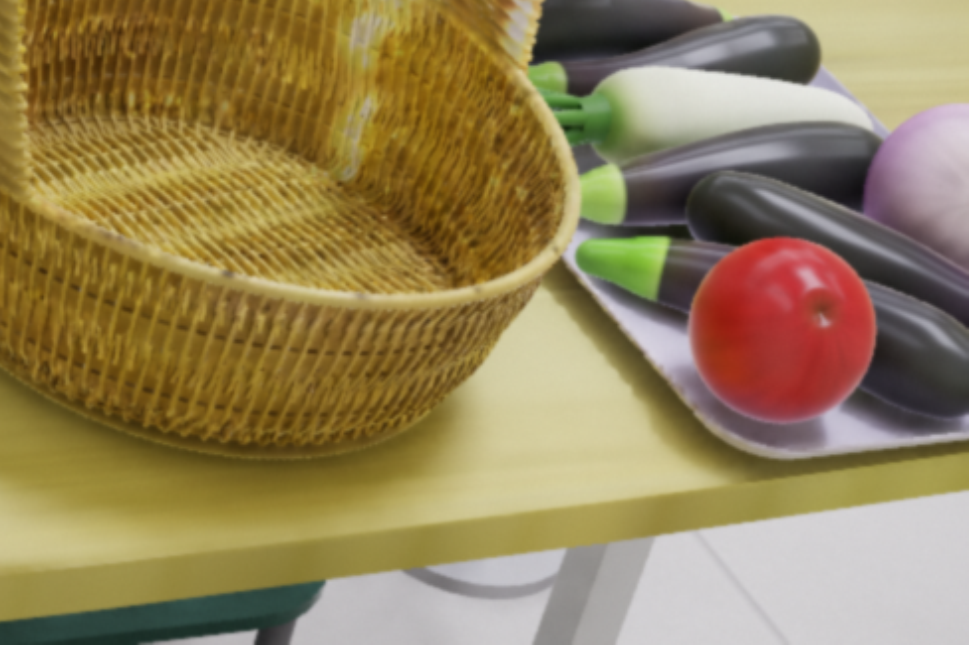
How far should the jaws open to grab the red tomato near column 809, row 324? (in feet) Format: JSON -> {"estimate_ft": 0.2}
